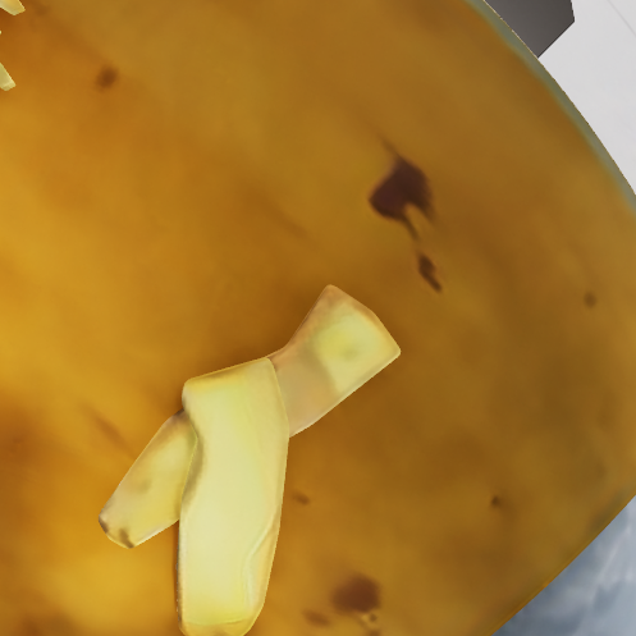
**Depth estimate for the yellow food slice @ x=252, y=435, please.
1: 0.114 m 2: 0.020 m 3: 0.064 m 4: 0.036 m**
1

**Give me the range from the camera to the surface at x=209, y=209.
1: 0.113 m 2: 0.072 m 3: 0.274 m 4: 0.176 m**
1

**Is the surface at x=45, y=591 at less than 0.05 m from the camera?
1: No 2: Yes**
1

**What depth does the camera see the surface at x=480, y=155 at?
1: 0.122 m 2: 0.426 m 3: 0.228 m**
1

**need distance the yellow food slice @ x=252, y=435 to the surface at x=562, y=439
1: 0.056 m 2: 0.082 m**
2

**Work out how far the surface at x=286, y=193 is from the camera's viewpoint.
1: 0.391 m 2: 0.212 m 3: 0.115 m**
3

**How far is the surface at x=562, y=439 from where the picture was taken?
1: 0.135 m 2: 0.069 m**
1

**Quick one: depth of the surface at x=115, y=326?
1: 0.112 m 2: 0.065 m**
1

